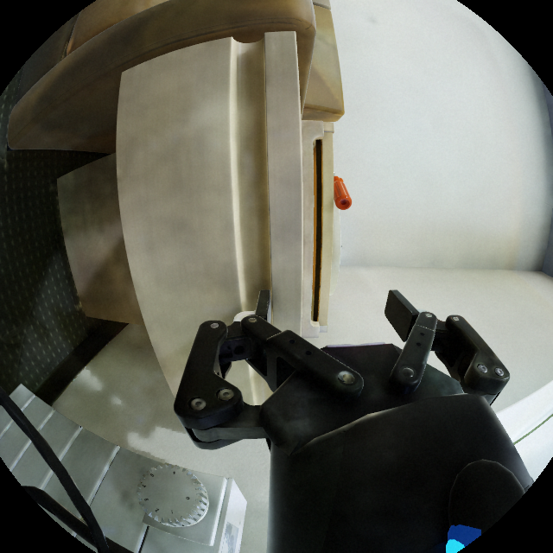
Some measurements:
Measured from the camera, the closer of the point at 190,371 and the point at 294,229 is the point at 190,371.
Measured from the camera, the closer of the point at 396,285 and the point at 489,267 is the point at 396,285.
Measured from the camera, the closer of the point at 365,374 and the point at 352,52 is the point at 365,374.
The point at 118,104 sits 0.11 meters from the camera.
